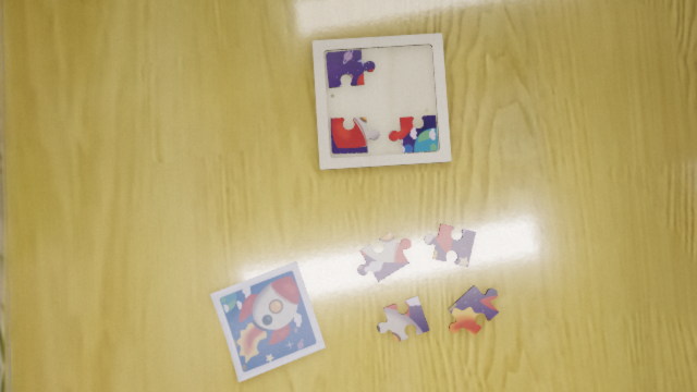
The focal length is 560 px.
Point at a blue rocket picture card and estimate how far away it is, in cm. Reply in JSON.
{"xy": [257, 338], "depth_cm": 45.9}
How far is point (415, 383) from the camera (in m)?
0.459
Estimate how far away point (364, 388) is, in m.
0.459
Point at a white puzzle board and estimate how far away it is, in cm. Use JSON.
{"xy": [422, 65], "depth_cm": 47.1}
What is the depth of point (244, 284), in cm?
46.0
